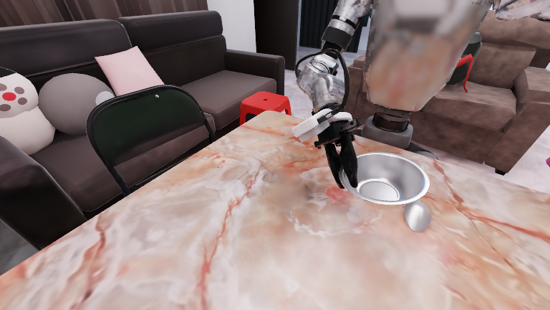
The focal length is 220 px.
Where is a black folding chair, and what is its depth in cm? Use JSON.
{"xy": [174, 107], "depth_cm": 94.7}
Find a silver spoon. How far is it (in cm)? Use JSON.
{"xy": [417, 210], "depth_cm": 38.6}
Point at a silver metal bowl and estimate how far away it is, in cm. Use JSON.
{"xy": [381, 187], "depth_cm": 37.0}
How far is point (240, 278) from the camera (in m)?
0.31
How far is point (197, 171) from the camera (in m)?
0.49
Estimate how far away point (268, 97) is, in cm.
160.0
